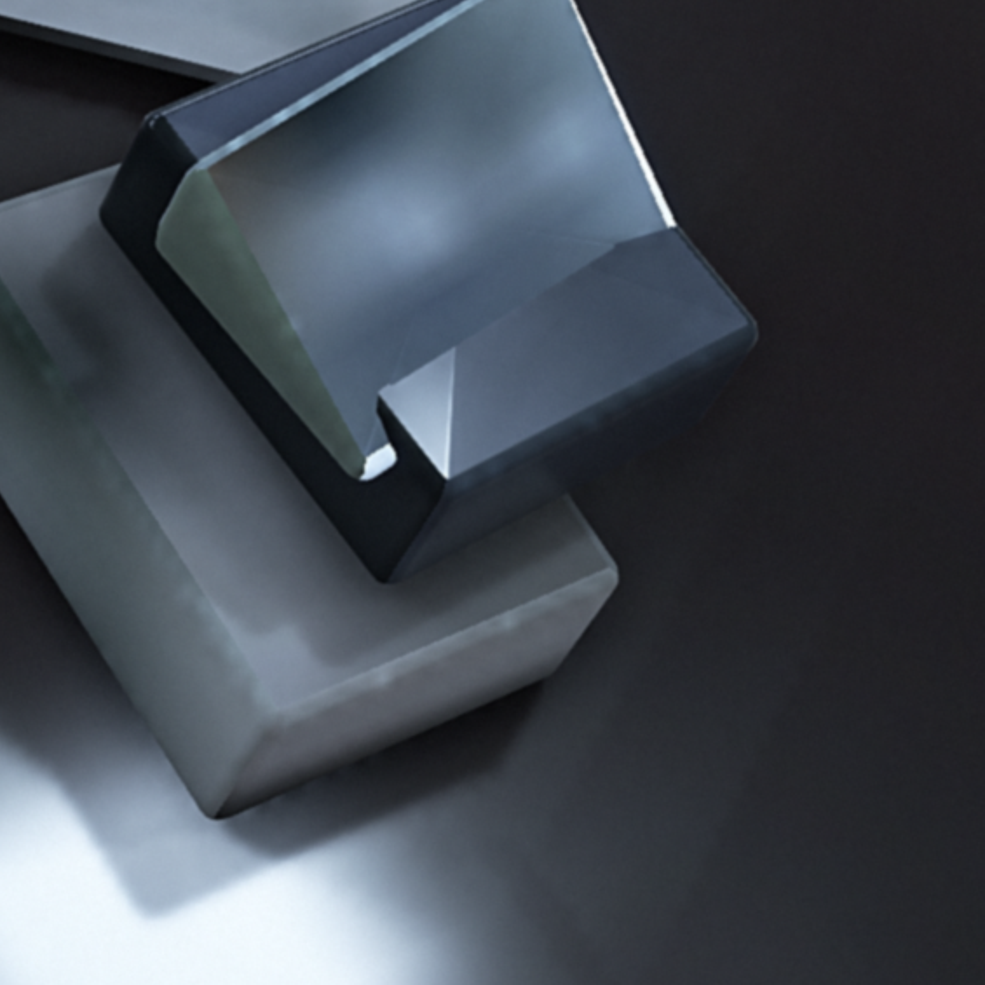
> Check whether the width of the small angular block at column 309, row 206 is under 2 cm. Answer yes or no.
no
